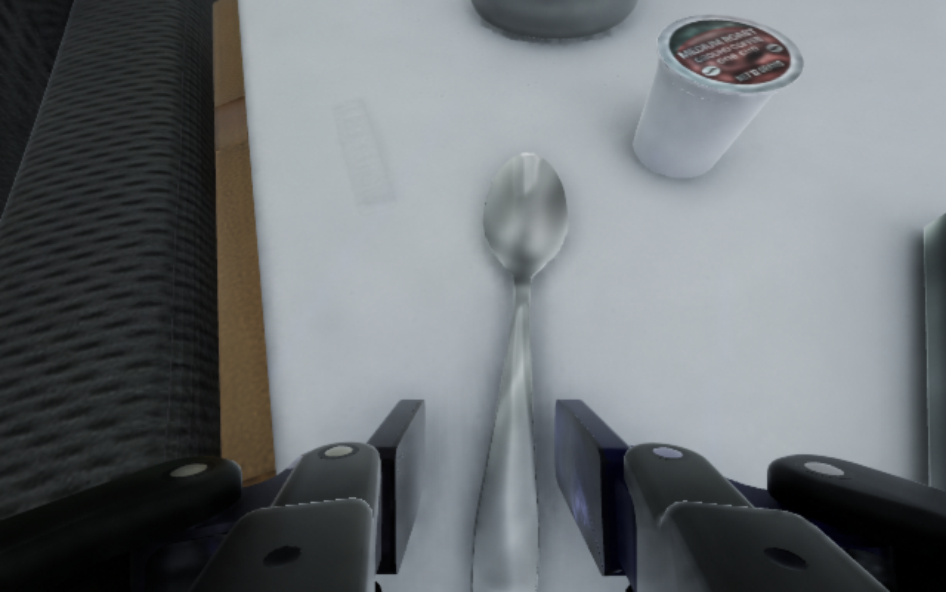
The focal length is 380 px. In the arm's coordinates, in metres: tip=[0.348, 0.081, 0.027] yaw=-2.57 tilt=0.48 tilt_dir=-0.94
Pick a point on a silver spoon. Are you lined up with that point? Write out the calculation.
Silver spoon: at (529, 190)
Where the gripper would land: (489, 443)
Offset right in the picture ≈ 0.019 m
Offset up in the picture ≈ 0.103 m
Picture right, in the arm's axes = (cos(yaw), sin(yaw)) = (cos(-2.57), sin(-2.57)) = (-0.841, -0.541)
Picture up, in the arm's axes = (-sin(yaw), cos(yaw)) = (0.541, -0.841)
Move = offset right × picture right + offset up × picture up = 0.019 × (-0.841, -0.541) + 0.103 × (0.541, -0.841) = (0.040, -0.097) m
Target = tip + move = (0.348, 0.081) + (0.040, -0.097) = (0.388, -0.016) m
Length of the move = √(0.040² + (-0.097)²) = 0.105 m
Lined up (within 0.02 m)? 0.105 ≥ 0.02, so no
